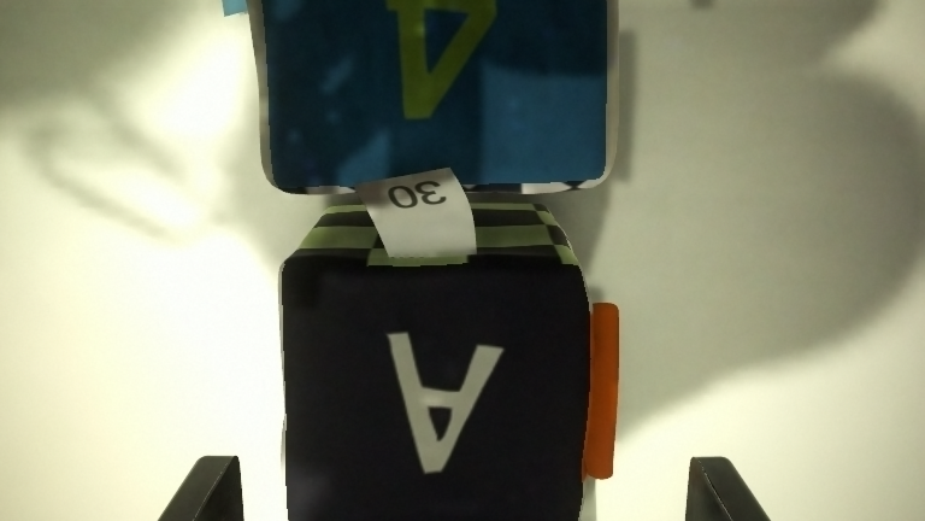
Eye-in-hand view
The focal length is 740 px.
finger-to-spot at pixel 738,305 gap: 0.15 m
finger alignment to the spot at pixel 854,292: 0.14 m right; 0.00 m up
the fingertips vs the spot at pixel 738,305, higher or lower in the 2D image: lower
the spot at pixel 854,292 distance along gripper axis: 0.11 m
